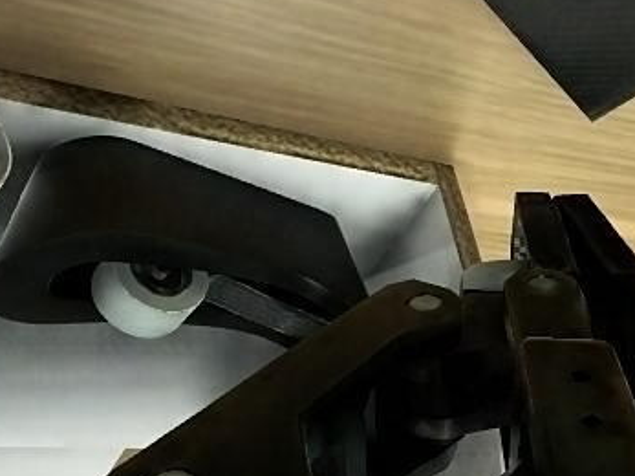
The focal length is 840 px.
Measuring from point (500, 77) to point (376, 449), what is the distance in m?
0.266

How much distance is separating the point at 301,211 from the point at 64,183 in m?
0.107

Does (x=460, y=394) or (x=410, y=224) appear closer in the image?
(x=460, y=394)

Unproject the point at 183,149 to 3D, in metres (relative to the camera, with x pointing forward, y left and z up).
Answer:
(0.349, 0.053, 0.036)

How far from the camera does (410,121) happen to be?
0.376 m

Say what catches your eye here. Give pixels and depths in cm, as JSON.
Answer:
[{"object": "black tape dispenser", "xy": [149, 213], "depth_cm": 31.6}]

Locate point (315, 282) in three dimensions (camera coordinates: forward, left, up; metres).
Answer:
(0.355, 0.000, -0.019)

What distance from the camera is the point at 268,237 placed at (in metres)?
0.352

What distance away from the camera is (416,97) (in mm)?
364

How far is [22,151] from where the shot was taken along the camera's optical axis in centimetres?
33.9

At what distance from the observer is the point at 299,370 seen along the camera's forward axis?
10.6cm

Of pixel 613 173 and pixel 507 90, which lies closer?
pixel 507 90

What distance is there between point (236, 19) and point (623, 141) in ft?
0.677

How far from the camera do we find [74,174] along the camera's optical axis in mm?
316

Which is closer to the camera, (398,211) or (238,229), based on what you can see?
(238,229)

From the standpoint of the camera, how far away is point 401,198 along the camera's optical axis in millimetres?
395

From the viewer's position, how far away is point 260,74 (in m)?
0.342

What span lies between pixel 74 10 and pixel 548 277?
0.235m
